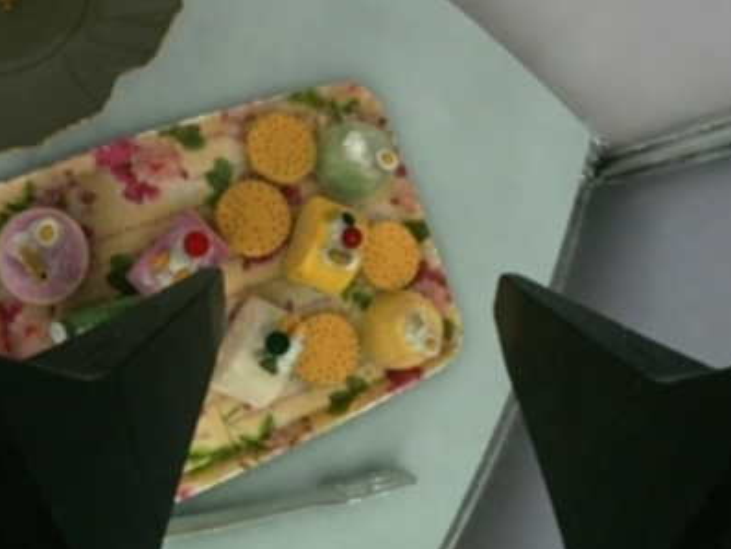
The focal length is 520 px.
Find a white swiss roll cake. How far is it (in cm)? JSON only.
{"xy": [262, 339], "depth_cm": 28.2}
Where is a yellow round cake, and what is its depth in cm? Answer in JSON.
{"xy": [411, 336], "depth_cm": 32.6}
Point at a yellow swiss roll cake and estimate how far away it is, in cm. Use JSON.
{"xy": [341, 251], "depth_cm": 29.9}
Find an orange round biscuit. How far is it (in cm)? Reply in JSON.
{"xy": [288, 146], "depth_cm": 33.5}
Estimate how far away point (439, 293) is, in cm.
37.3
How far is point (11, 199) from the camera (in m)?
0.276
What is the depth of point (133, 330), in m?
0.074
